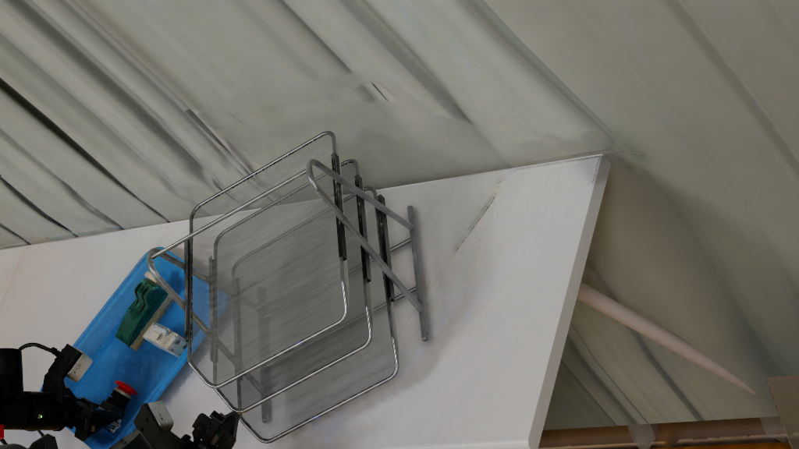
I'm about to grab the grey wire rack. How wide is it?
Around 1.3 ft.
